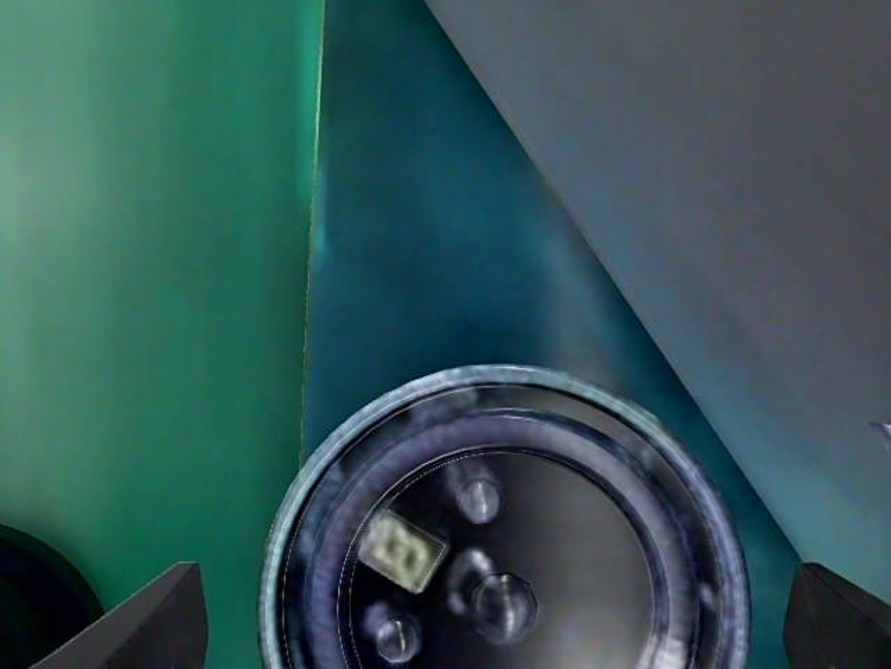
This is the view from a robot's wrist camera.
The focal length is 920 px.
Does the extended centerline of the gripper come within 0.01 meters of the spot at [593, 442]?
(1) Yes (2) No
2

For alignment with the spot at [521, 463], how much vertical motion in the tool frame does the gripper need?
0.015 meters up

Is the spot at [745, 538] sitting left or right of the fingertips?
(1) right (2) left
1

The gripper needs to line up with the spot at [521, 463]; what side-to-side move does that take?
0.004 meters to the right

